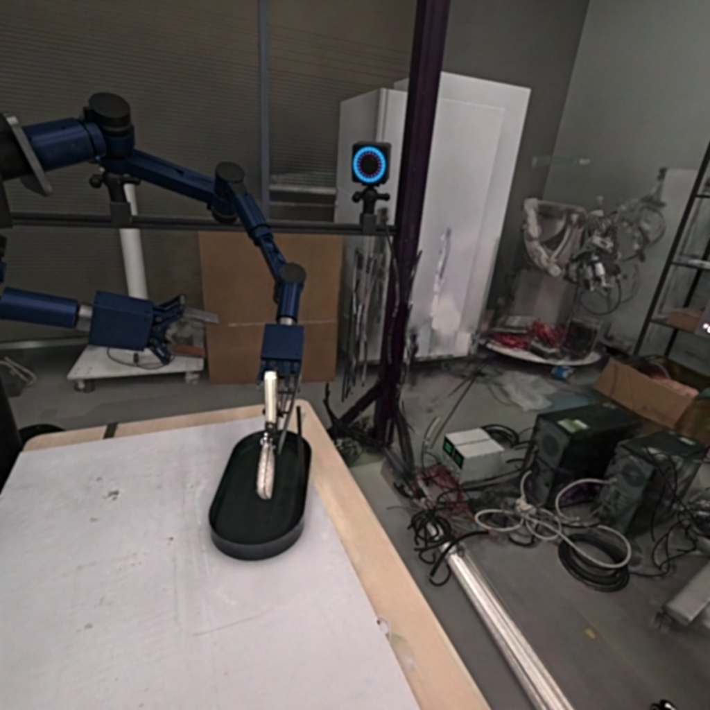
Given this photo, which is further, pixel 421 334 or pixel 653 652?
pixel 421 334

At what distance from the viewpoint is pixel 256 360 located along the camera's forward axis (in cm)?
236.7

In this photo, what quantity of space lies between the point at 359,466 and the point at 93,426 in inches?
49.41

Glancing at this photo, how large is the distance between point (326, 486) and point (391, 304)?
1.02m

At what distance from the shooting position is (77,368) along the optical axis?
7.240ft

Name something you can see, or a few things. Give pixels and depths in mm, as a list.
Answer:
- power supply [469,462]: 1690 mm
- black holder [240,505]: 706 mm

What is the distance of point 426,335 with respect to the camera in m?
2.53

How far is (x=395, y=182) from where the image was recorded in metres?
2.04

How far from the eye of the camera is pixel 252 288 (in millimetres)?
2195

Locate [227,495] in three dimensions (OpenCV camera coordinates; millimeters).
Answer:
(-222, 245, 726)

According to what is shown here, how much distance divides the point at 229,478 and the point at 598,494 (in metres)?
1.48

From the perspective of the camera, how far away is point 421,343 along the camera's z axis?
8.361ft

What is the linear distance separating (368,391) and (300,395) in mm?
587

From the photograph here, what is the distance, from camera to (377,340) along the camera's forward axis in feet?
7.98

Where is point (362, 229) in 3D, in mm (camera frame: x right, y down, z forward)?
(27, -468, 1557)

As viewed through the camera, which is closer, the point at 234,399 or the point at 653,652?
the point at 653,652

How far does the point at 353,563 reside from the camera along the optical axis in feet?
2.12

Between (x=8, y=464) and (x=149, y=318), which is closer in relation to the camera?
(x=149, y=318)
